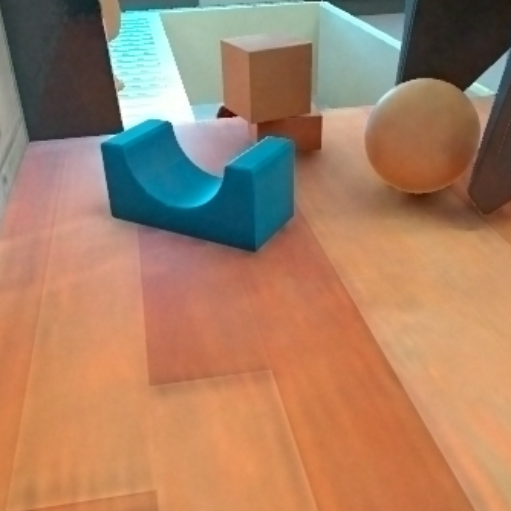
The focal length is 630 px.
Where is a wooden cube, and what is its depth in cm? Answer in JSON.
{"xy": [262, 91], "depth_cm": 26.0}
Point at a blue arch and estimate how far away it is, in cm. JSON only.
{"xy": [254, 178], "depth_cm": 19.2}
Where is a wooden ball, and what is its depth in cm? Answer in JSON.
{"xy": [438, 124], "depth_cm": 21.3}
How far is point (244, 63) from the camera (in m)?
0.256
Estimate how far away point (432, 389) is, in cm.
14.9
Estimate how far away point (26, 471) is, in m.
0.132
